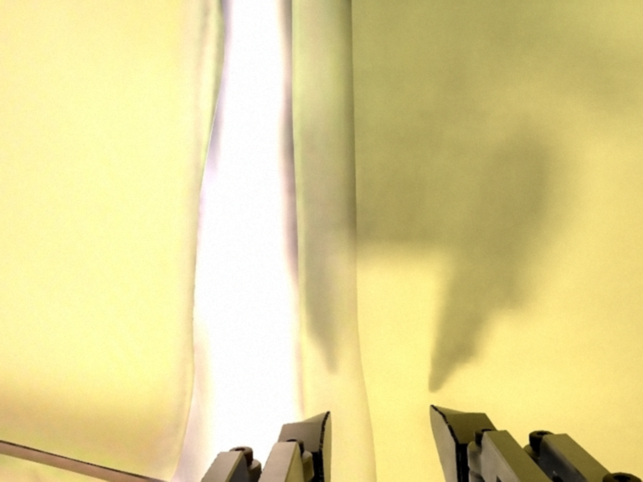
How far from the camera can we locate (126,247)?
0.240 metres

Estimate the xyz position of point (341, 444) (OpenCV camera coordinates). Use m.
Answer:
(0.008, 0.081, 0.265)

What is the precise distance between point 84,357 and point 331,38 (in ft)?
0.520

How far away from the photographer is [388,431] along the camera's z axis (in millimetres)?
253

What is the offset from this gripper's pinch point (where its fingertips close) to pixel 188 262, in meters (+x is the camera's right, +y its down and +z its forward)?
(-0.070, -0.054, 0.012)

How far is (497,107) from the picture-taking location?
19.8 cm

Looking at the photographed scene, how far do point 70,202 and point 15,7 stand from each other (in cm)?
6.7

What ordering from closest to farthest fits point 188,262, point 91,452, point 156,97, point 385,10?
point 385,10 → point 156,97 → point 188,262 → point 91,452

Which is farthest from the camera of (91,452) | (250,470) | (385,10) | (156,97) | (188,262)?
(91,452)

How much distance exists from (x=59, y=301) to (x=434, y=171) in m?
0.151

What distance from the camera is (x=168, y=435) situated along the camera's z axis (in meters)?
0.276

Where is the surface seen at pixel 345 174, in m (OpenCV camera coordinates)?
(0.008, -0.022, 0.219)

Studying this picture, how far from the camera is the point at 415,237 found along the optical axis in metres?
0.219

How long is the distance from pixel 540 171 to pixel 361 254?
64 millimetres

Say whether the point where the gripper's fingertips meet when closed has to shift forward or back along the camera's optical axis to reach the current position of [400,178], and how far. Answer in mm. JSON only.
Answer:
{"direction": "back", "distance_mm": 21}

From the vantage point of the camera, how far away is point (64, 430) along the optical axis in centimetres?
28.2

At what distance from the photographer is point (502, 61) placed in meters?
0.192

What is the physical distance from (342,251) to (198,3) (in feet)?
0.304

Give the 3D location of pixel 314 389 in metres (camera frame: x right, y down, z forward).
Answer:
(-0.003, 0.058, 0.258)

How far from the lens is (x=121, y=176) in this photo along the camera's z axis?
0.750ft

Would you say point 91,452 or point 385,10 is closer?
point 385,10

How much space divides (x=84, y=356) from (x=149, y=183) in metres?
0.083

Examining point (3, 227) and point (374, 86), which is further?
point (3, 227)

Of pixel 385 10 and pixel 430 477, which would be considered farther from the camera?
pixel 430 477

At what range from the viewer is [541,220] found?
0.209 meters

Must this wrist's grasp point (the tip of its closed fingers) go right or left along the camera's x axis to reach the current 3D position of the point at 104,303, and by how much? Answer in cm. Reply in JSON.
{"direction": "left", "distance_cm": 10.3}

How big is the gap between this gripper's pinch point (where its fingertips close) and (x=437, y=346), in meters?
0.032
